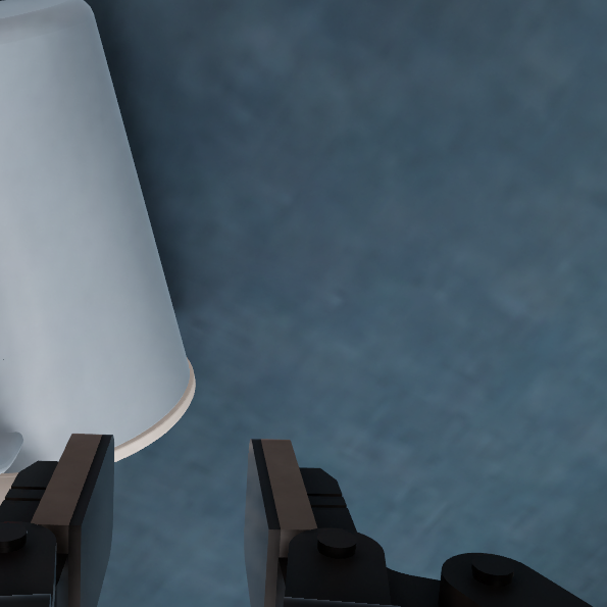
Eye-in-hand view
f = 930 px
[INFO] the point at (20, 497) range from camera: 135mm.
[INFO] the point at (69, 471) depth from viewpoint: 136mm.
[INFO] deeper of the point at (312, 494) and the point at (111, 148): The point at (111, 148).
[INFO] foreground pick, the point at (260, 536) vs the point at (53, 442): The point at (260, 536).
[INFO] measured depth of the point at (71, 541): 120mm.
[INFO] the point at (20, 497) to the point at (312, 494) dist: 44mm.
